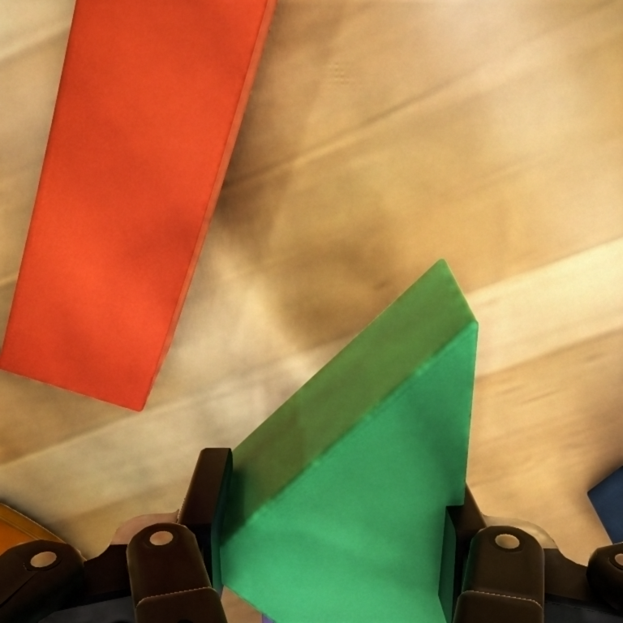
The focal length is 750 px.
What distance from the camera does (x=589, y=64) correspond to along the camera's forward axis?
188 millimetres

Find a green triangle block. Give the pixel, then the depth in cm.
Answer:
[374, 508], 14.4 cm

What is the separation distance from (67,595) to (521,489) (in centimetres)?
16.1

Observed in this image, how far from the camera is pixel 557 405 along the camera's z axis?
227mm

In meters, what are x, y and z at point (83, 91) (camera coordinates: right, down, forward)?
(-0.047, -0.046, 0.156)

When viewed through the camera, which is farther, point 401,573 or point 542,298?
point 542,298

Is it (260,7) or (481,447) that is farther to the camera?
(481,447)

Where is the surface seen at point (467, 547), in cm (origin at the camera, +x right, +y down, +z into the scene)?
(2.8, 4.3, 13.5)

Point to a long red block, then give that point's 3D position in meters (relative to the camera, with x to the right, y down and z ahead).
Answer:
[105, 269], at (-0.047, -0.010, 0.172)

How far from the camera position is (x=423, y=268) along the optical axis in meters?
0.21

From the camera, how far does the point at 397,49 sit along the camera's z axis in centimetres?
18.7

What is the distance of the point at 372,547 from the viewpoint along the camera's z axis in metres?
0.15

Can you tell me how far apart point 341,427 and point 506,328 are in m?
0.09

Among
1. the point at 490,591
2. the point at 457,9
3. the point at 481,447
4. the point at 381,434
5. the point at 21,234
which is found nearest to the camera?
the point at 490,591

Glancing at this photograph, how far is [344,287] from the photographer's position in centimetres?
21.2

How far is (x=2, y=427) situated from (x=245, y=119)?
0.404 feet

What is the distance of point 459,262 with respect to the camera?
0.21 m

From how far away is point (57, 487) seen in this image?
24.2 cm
